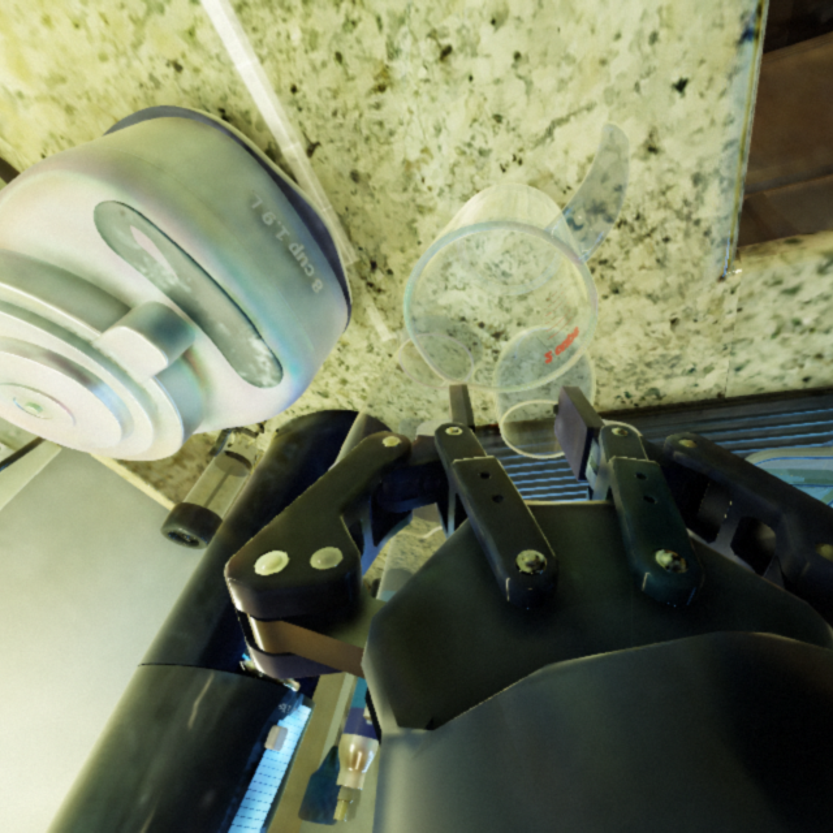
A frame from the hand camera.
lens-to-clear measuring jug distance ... 32.6 centimetres.
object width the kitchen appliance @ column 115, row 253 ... 25.7 centimetres.
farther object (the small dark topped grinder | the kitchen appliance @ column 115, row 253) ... The small dark topped grinder.
